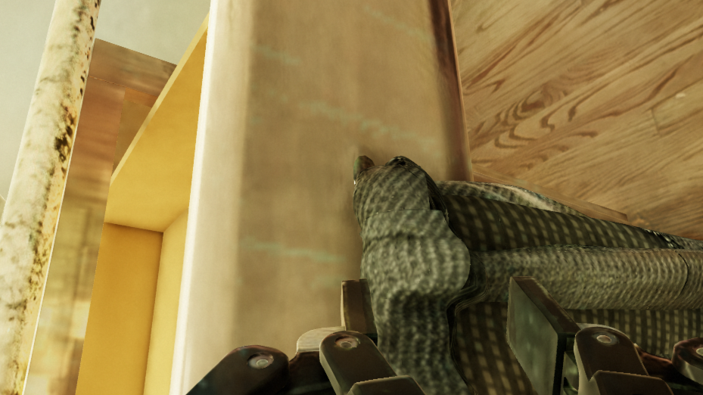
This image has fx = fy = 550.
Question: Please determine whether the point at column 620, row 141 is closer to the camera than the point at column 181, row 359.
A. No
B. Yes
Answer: A

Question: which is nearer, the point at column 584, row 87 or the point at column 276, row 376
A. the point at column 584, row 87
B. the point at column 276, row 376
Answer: B

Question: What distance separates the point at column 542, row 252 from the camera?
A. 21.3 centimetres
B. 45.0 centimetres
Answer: A

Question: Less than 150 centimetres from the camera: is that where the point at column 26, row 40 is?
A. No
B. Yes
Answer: B

